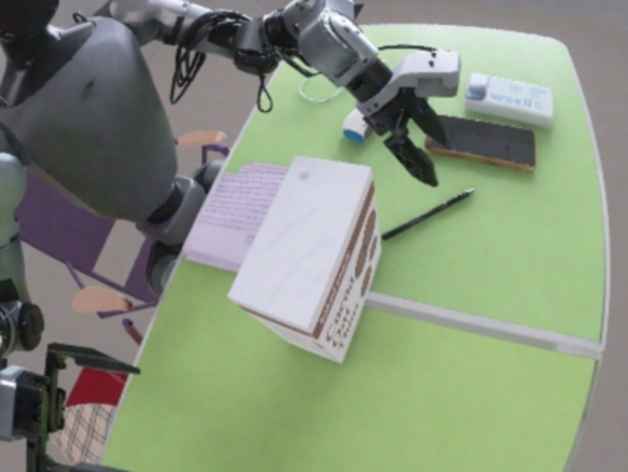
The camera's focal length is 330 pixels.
Between the white power bank located at (497, 95) and the white box located at (295, 272), the one lying at greater depth is the white power bank.
Of the two, the surface at (431, 80) and the black phone located at (473, 137), the one nearest the camera is the surface at (431, 80).
From where the picture was taken, the surface at (332, 220) is about 25.2 cm away.
